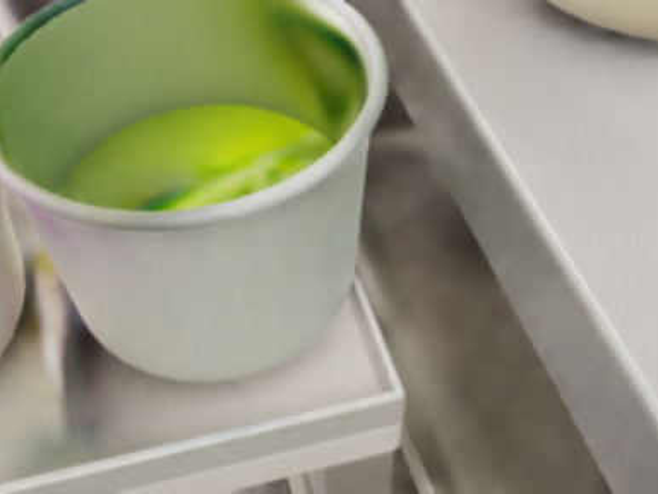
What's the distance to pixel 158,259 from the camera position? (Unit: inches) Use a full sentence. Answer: Along the camera's viewing axis, pixel 158,259 is 9.6in out.
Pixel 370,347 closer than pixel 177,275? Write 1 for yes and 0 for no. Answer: 0
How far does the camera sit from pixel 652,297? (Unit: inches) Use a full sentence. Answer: The camera sees pixel 652,297 at a depth of 9.0in.
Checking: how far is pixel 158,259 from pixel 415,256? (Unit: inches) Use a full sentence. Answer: A string stretched from pixel 158,259 to pixel 415,256 would measure 16.4in.
